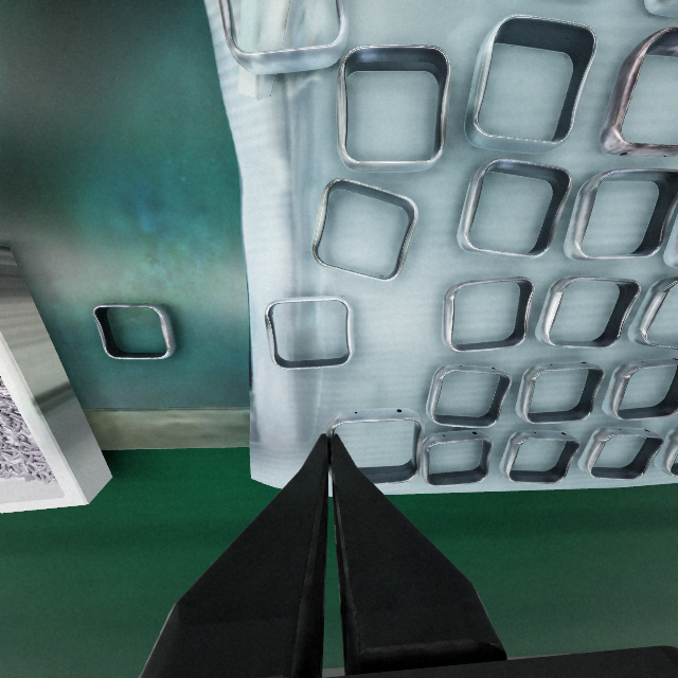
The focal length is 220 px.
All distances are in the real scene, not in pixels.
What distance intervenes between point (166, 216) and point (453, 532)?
39.3 cm

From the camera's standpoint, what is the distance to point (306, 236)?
11.1cm

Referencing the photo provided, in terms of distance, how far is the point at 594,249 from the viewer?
0.377 ft

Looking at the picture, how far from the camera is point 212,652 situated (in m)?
0.028

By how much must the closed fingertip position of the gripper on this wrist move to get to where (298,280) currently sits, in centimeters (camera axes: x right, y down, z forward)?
(-1.8, -8.3, 1.2)

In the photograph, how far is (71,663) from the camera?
0.294 metres

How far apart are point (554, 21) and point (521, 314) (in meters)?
0.111

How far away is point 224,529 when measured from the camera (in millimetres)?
231

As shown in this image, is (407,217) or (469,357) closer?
(407,217)

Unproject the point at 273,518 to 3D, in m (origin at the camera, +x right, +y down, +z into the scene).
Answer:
(-0.015, 0.040, 0.049)

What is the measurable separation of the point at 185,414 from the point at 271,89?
0.684 feet

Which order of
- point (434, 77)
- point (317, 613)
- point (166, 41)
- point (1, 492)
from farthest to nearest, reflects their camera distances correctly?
1. point (1, 492)
2. point (166, 41)
3. point (434, 77)
4. point (317, 613)

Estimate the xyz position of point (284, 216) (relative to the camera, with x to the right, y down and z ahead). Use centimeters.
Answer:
(-2.8, -6.2, 11.1)

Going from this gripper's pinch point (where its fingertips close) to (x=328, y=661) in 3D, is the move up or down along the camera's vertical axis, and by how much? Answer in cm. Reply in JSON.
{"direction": "down", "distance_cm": 41.9}

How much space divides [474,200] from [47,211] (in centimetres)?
23.8

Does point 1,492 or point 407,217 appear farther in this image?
point 1,492

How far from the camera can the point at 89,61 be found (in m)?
0.112

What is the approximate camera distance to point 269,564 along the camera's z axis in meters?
0.038

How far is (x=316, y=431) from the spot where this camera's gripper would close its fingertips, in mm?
41

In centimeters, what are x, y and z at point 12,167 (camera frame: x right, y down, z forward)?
(-18.5, -9.7, 12.4)

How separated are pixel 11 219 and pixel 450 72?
0.246 metres

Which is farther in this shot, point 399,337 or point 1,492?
point 1,492

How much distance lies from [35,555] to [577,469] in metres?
0.519

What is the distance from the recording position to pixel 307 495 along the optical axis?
57 millimetres

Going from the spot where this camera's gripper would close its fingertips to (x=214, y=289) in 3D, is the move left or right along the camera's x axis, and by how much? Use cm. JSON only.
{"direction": "left", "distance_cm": 7.9}

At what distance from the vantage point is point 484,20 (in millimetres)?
87

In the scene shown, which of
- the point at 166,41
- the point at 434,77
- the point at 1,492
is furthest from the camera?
the point at 1,492
